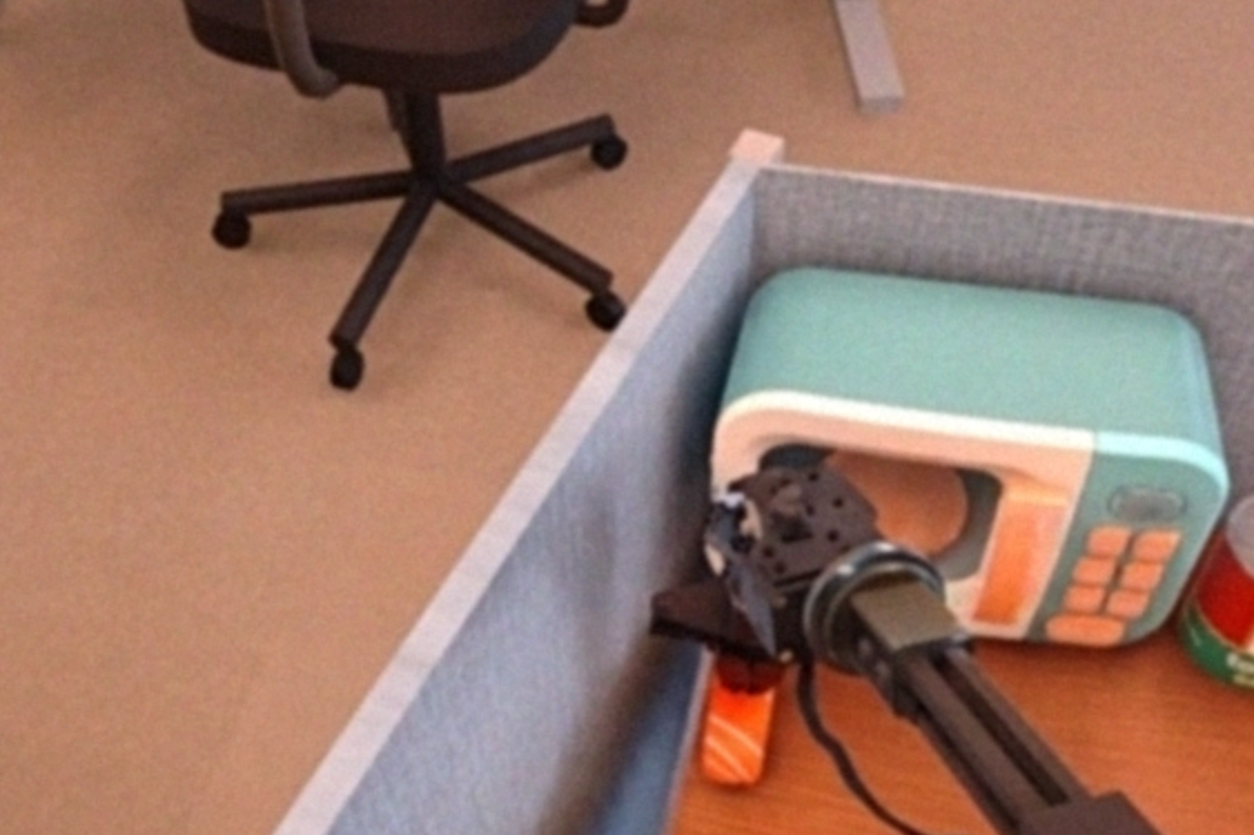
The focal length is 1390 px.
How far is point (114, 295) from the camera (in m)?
2.028
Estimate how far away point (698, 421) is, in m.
0.732
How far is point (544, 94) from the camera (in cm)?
231.2
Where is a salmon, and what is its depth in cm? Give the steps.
Pixel: (738, 731)
Edges: (727, 781), (743, 692)
Size in pixels = √((743 - 727)² + (781 - 692)²) = 90 px
Real size ≈ 4.3 cm
Distance = focal length × real size / size in pixels = 1390 × 4.3 / 90 = 66.4 cm
